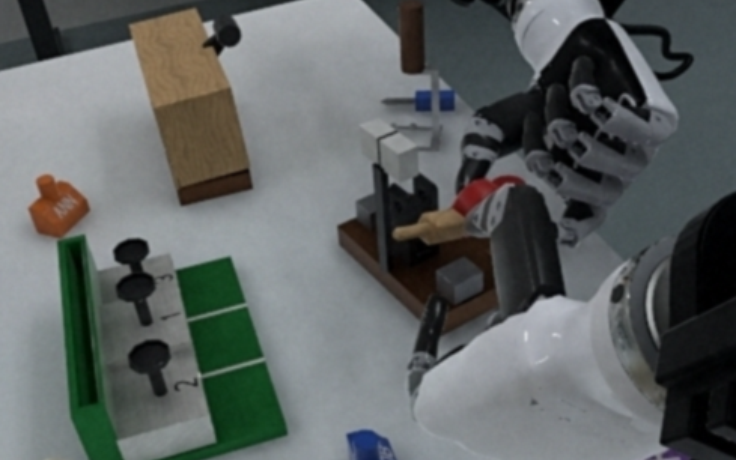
**Question:** Depth estimate for the box at [211, 167], please.
**Answer:** 71.1 centimetres

**Question:** So how far is the orange name block at [65, 208] from the box at [211, 167]?
**Answer:** 12.2 centimetres

**Question:** Work out how far the spot at [170, 378] is from the spot at [45, 421].
**Answer:** 9.5 centimetres

**Question:** Who is nearer to the camera, the orange name block at [65, 208] or the spot at [360, 326]?
**Answer:** the spot at [360, 326]

**Question:** Is the spot at [170, 378] less than 30 centimetres out from the lens?
**Answer:** no

